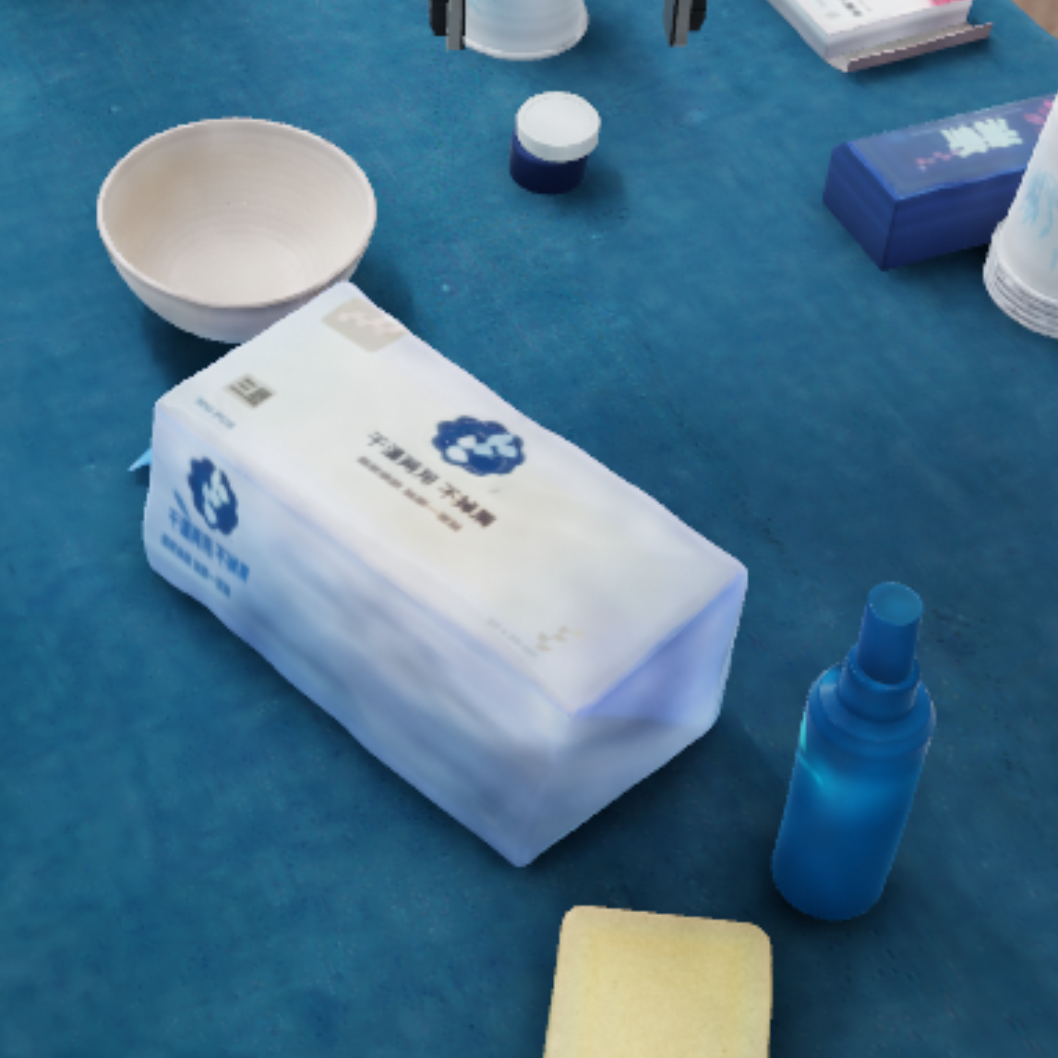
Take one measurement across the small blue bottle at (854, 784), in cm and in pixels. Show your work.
Physical span ≈ 4.1 cm
Edge pixels: (792, 769), (913, 799)
Span in pixels = sqrt((913 - 792)^2 + (799 - 769)^2) = 125 px
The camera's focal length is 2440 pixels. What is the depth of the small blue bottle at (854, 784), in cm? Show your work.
Depth = focal length * physical span / span in pixels = 2440 * 4.1 / 125 = 80.0 cm
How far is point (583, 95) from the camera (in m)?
1.19
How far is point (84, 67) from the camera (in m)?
1.19
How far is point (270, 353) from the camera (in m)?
0.93
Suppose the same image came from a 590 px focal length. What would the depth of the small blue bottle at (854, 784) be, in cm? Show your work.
Depth = focal length * physical span / span in pixels = 590 * 4.1 / 125 = 19.4 cm
